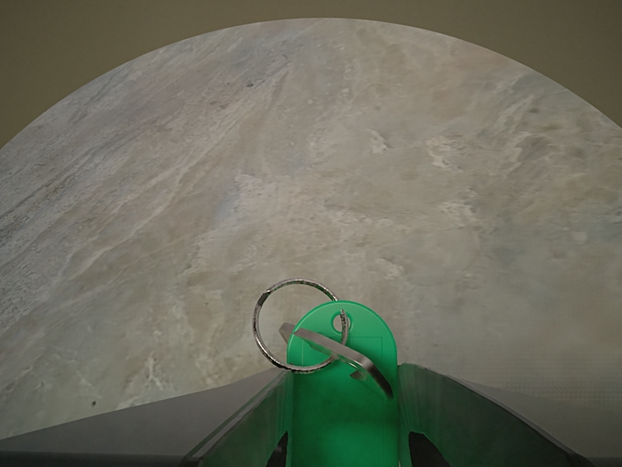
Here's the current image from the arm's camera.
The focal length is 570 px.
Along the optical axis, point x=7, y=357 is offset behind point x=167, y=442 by 0.235m.
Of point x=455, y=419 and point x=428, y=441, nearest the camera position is point x=455, y=419.
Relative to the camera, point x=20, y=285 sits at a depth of 0.320m.
